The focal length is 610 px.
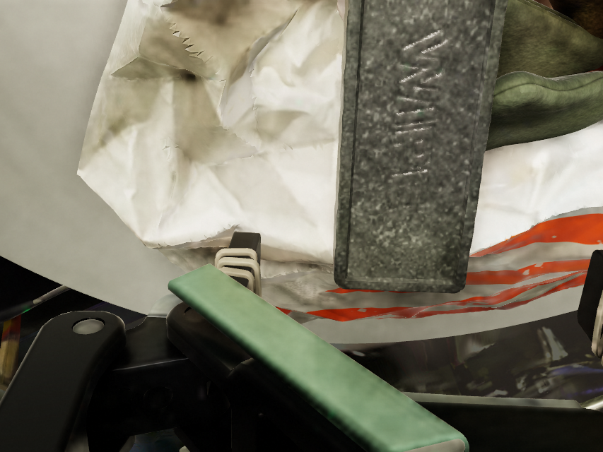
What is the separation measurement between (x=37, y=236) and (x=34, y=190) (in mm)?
36

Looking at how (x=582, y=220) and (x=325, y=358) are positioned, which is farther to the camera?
(x=582, y=220)

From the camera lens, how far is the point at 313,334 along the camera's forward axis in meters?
0.093

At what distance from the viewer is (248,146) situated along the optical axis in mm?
242

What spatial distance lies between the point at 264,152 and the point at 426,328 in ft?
1.122

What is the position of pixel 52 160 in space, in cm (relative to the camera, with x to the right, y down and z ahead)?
(-11.8, -3.1, 29.0)

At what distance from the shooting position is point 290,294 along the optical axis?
13.31 inches

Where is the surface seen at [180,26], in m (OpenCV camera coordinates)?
(-0.040, -0.066, 0.201)

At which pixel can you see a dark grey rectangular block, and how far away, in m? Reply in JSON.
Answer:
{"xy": [415, 232], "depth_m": 0.215}

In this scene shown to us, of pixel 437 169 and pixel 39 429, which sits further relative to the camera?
pixel 437 169

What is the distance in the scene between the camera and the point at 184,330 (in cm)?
10.6

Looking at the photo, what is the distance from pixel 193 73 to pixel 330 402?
0.174m

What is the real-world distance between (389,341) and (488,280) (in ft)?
0.834

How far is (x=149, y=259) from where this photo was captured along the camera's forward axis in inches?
14.46

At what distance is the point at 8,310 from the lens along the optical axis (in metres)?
1.810

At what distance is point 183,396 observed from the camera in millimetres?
111

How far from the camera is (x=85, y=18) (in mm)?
239

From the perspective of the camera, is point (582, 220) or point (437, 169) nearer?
point (437, 169)
